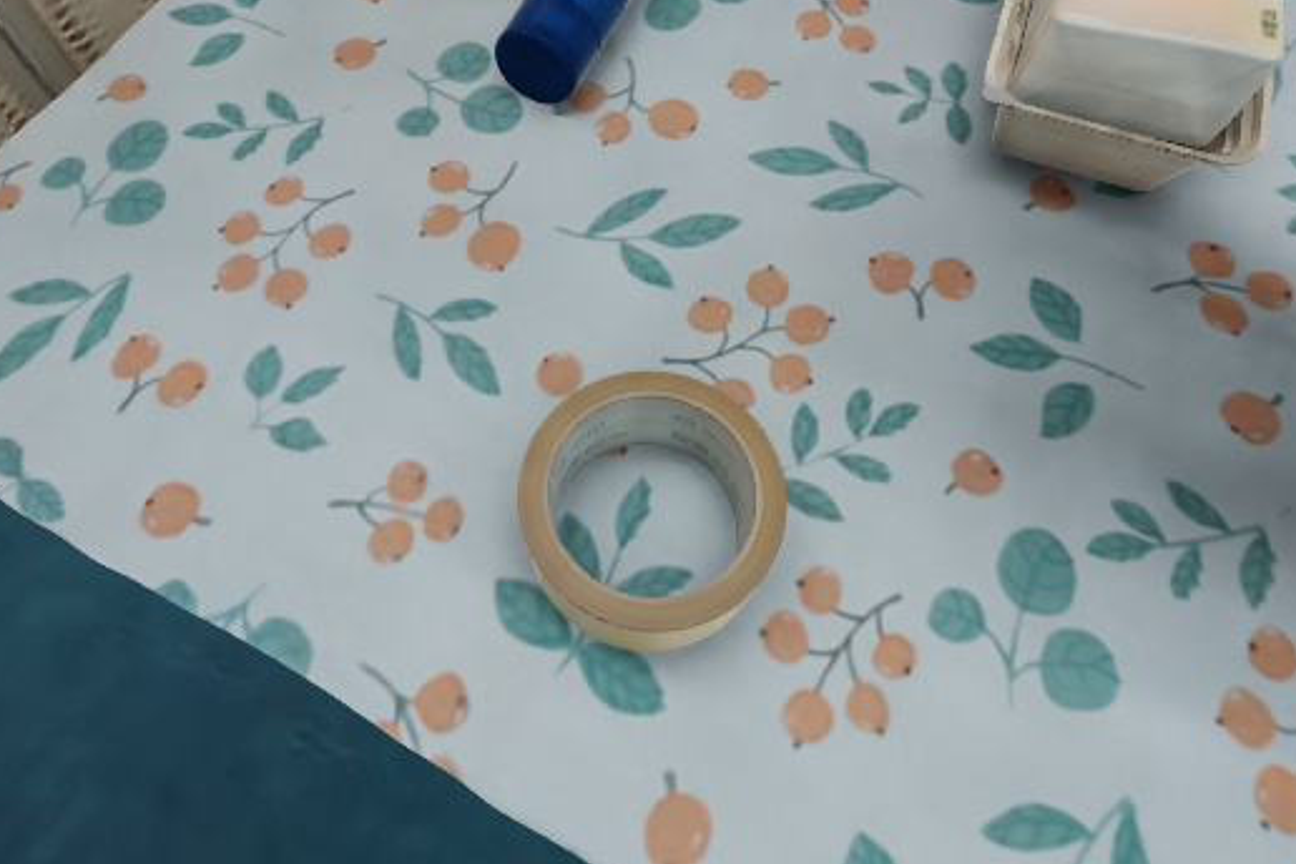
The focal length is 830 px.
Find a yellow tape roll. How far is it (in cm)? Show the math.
Location: (747, 470)
Edges: (651, 371), (651, 650)
Span in pixels = 650 - 371 = 279 px
True span ≈ 10.3 cm
Depth = focal length · true span / span in pixels = 830 · 10.3 / 279 = 30.6 cm
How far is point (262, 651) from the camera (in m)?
0.329
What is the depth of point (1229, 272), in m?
0.397
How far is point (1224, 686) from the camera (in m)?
0.316
